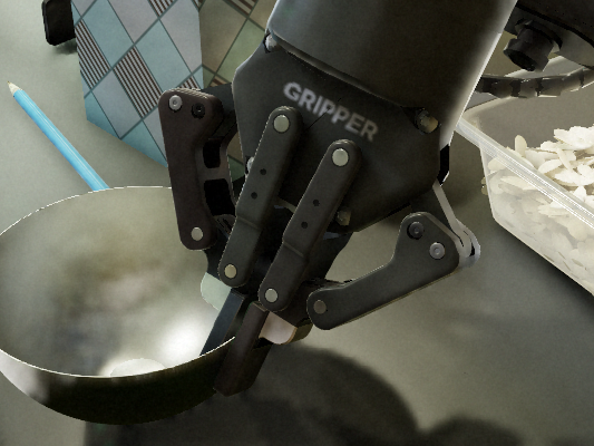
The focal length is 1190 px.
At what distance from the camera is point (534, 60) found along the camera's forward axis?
455 millimetres

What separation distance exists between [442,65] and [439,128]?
24 millimetres

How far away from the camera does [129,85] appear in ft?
2.114

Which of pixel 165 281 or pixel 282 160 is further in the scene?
pixel 165 281

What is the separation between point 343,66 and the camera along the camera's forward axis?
37.8 cm

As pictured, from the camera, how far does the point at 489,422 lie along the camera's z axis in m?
0.495

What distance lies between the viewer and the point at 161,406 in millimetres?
434

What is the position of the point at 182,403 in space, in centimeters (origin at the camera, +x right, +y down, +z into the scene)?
(-4.2, 6.7, 43.9)

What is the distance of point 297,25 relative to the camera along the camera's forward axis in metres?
0.389

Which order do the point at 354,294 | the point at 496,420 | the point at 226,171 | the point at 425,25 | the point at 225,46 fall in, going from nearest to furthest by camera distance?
the point at 425,25 → the point at 354,294 → the point at 226,171 → the point at 496,420 → the point at 225,46

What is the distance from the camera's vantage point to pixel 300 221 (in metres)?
0.409

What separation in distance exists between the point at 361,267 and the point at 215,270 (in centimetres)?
15.8

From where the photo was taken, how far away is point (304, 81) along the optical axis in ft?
1.355

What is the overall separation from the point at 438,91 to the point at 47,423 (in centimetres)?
22.6

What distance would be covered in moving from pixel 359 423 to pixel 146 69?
0.234 metres

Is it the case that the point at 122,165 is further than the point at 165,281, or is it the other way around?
the point at 122,165

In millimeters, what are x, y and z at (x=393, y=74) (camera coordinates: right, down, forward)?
(31, -47, 378)

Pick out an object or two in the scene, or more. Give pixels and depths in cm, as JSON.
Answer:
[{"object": "blue pencil", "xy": [96, 181], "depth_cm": 63.1}]
